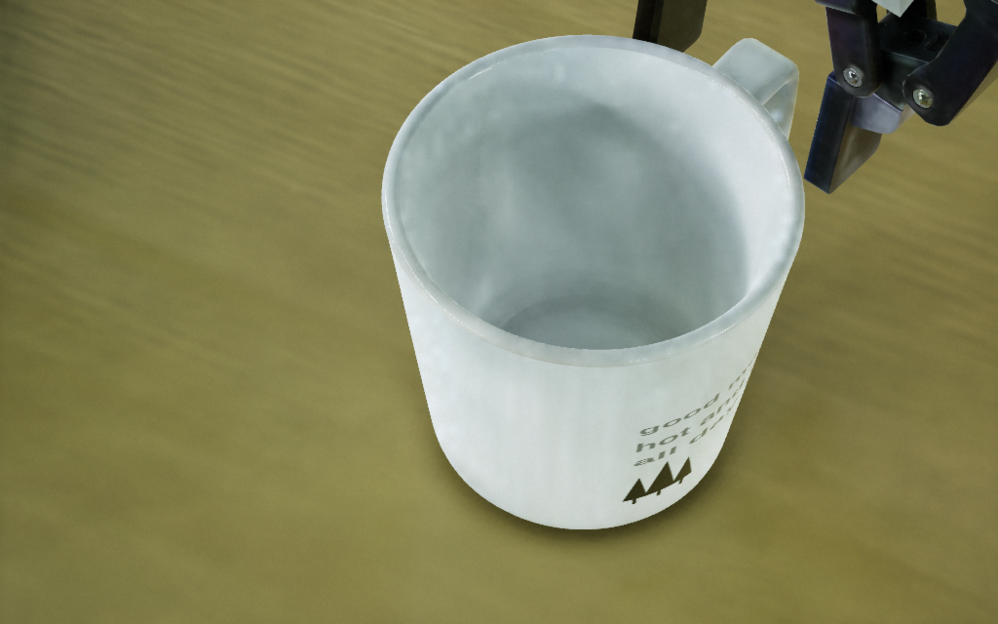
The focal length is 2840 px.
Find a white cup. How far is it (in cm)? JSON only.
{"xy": [559, 389], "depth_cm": 62.5}
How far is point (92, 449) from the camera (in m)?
0.705
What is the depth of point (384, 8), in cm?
79.5
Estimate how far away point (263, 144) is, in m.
0.764
